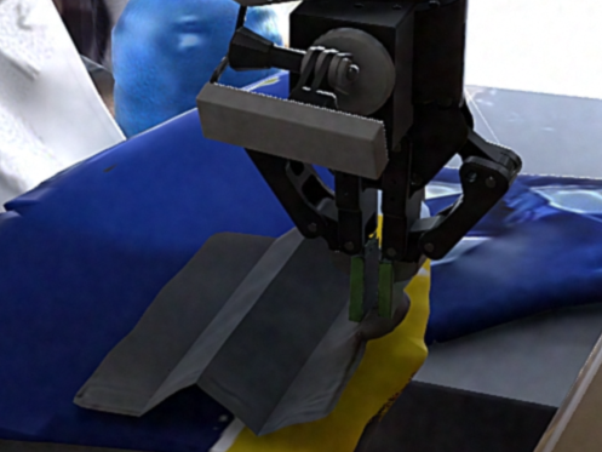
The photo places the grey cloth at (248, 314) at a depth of 1.0 metres.
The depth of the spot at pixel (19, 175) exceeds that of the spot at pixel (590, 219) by 0.8 metres.
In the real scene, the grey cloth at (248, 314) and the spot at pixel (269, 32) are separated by 1.6 metres, point to point.
